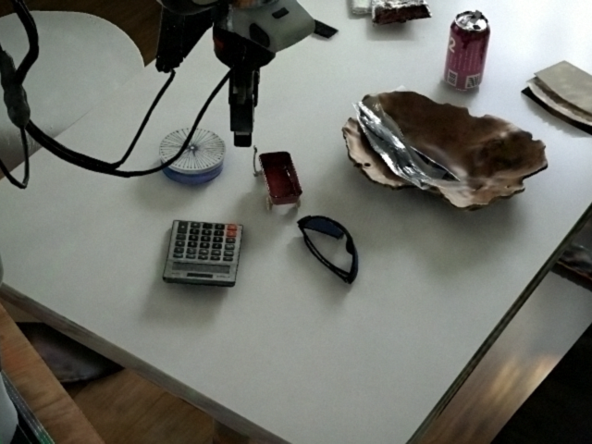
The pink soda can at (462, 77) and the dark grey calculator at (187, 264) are 0.61 m apart.
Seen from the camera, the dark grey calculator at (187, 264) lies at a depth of 1.98 m.
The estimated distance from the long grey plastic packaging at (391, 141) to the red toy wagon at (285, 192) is 0.19 m.
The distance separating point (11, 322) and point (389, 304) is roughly 0.52 m.
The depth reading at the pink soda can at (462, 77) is 2.30 m.
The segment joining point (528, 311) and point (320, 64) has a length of 0.89 m.
